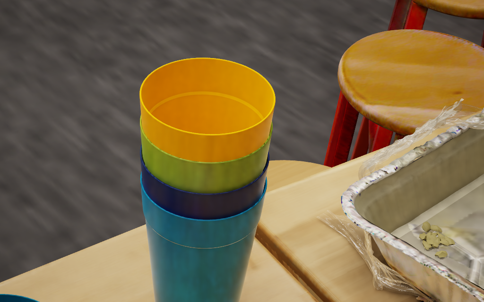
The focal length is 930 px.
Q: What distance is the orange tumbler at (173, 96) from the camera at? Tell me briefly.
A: Approximately 0.69 m.
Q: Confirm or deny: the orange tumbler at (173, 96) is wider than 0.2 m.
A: no
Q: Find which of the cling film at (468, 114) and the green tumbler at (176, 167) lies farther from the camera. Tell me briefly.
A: The more distant is the cling film.
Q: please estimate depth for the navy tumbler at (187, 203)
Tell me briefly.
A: Its depth is about 0.65 m.
